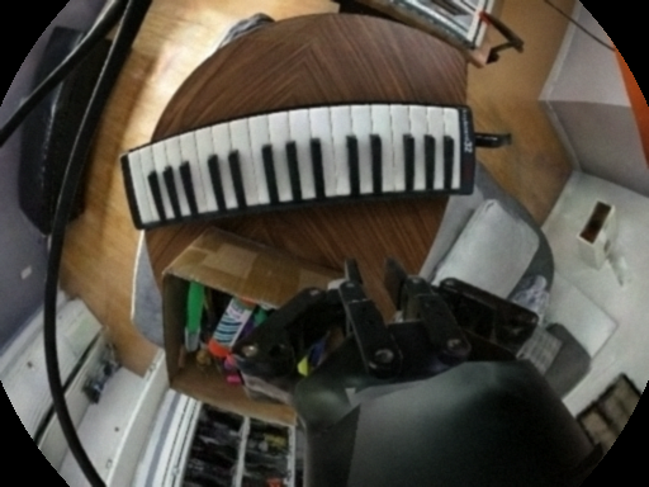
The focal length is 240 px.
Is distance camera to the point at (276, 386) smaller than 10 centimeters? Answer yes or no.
Yes.
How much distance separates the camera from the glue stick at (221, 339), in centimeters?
23.9 centimeters.
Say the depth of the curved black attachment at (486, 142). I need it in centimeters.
21.3 centimeters.
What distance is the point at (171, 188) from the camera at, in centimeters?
21.2 centimeters.
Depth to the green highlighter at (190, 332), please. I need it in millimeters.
242 millimeters.
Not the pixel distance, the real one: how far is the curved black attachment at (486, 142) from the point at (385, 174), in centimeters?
13.1 centimeters.
